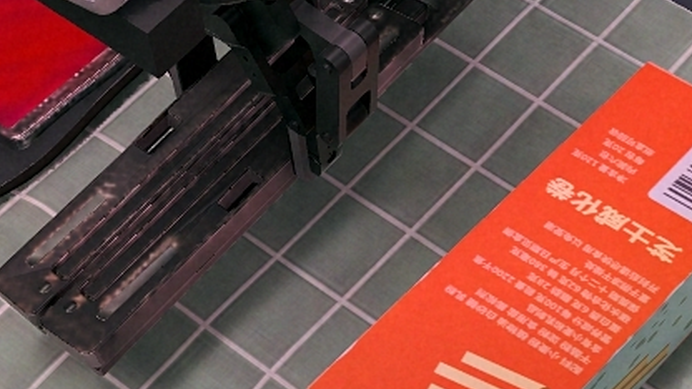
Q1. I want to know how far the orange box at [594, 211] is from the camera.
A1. 792mm

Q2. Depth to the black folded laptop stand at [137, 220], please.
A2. 802mm

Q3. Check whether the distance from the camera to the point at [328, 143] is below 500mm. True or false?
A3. false

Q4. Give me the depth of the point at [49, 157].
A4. 884mm

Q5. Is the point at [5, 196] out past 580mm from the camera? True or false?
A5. true

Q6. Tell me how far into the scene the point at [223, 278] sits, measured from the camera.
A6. 843mm

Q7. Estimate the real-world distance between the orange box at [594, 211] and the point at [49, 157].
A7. 259mm

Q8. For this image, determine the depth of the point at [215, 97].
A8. 833mm

